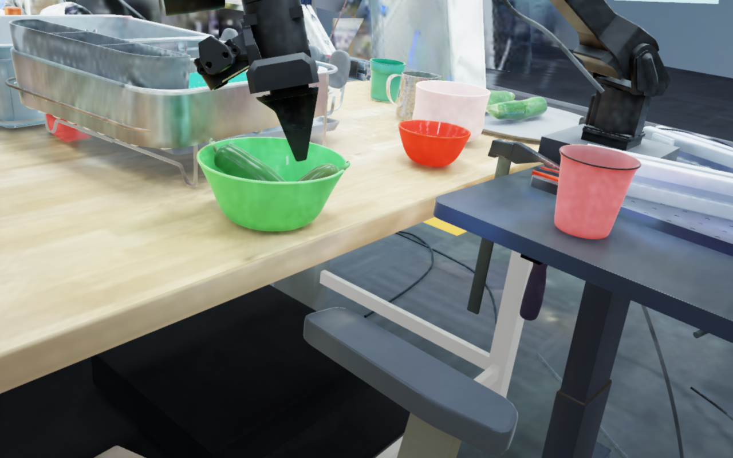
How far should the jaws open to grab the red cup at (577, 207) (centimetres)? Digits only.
6.6
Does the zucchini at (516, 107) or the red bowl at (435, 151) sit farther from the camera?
zucchini
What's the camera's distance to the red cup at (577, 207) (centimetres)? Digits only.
63.8
